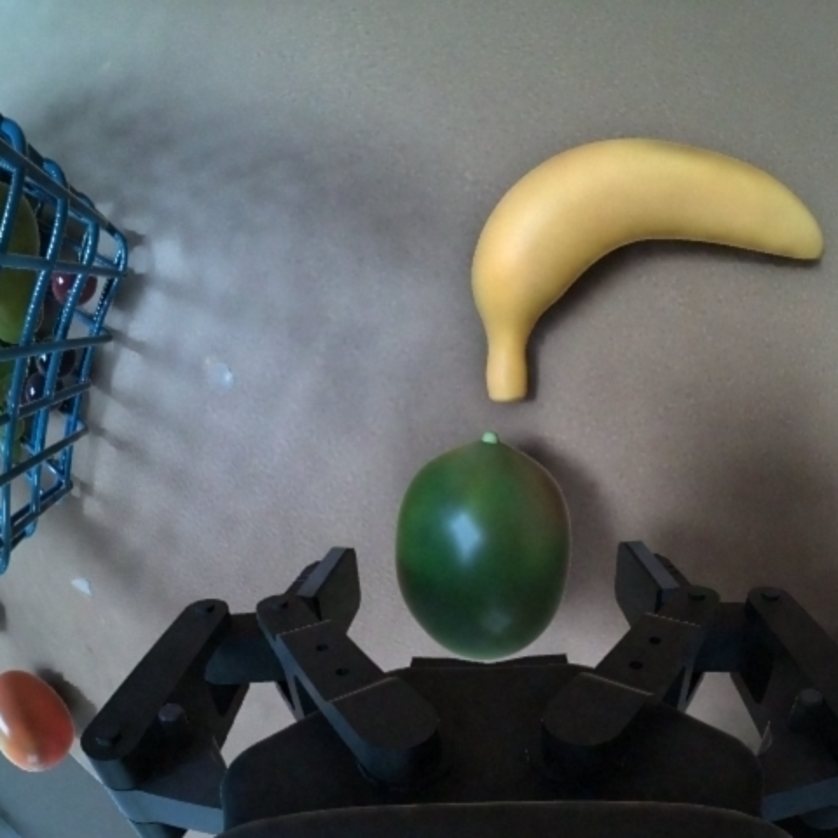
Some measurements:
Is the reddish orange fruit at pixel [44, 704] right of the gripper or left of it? Left.
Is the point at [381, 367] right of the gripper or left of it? Left.
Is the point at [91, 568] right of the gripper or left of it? Left.
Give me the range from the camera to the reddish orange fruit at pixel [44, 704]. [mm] Approximately 171 mm.
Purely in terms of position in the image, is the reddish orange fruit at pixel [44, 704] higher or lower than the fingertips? Lower.
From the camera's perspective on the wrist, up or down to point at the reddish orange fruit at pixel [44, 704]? Down.
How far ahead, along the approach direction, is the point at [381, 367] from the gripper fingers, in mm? Approximately 35 mm.
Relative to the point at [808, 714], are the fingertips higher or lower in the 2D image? Higher.
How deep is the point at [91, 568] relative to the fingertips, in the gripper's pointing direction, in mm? Approximately 35 mm.
